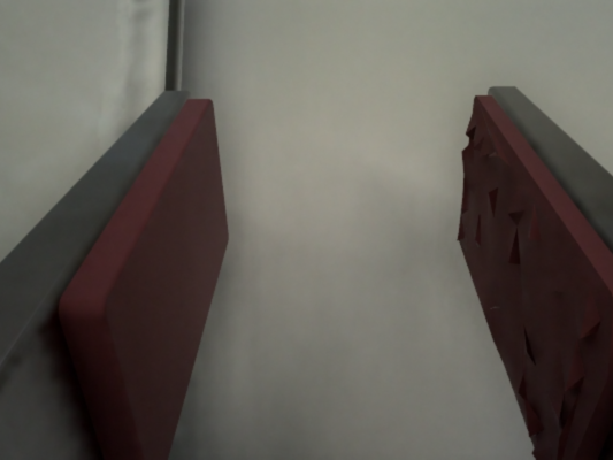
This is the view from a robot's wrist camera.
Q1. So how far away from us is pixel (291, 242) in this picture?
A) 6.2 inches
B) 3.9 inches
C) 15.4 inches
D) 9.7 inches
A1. B)

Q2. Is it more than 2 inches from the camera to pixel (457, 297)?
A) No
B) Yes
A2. B)

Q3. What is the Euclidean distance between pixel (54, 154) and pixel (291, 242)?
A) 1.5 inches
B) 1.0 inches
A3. A)

